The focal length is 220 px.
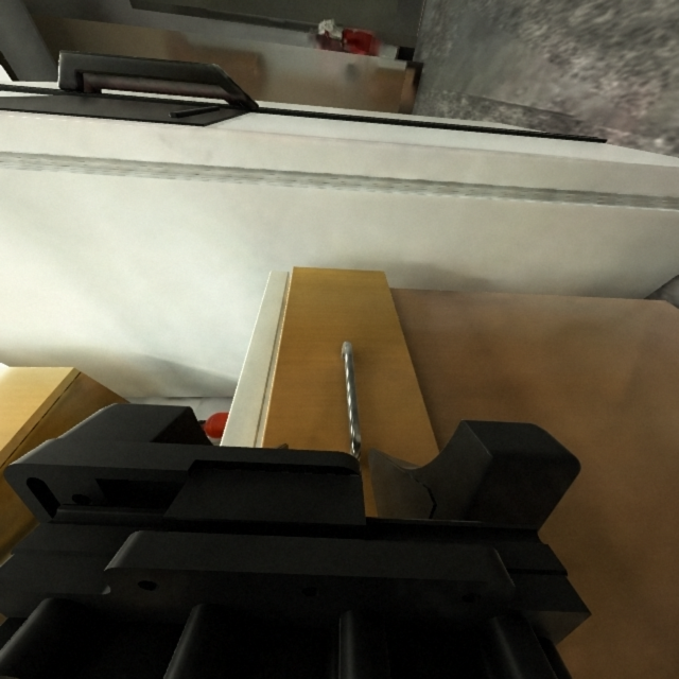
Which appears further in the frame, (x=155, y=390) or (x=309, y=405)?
(x=155, y=390)

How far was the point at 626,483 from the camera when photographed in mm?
210

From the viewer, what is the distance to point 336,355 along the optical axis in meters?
0.236

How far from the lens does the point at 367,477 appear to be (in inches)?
6.51

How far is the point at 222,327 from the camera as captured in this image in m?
0.540

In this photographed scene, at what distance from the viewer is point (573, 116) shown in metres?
0.695

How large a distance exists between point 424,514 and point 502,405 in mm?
248

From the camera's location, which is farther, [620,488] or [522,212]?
[522,212]

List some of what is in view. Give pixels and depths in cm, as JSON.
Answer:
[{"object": "white panel", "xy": [282, 139], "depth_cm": 28.3}]

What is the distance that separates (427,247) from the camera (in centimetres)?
40.3

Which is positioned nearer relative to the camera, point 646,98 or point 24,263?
point 24,263

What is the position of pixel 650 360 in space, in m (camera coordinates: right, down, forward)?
(0.462, 0.031, 0.321)

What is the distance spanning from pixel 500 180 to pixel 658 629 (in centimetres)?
47.7

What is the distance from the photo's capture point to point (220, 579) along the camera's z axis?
1.01 inches

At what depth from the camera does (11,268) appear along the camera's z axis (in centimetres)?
40.4

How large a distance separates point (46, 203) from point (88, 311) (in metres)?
0.246

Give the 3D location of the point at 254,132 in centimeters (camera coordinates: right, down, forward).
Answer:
(-11.0, -26.8, 27.9)

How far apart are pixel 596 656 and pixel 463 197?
0.478 metres
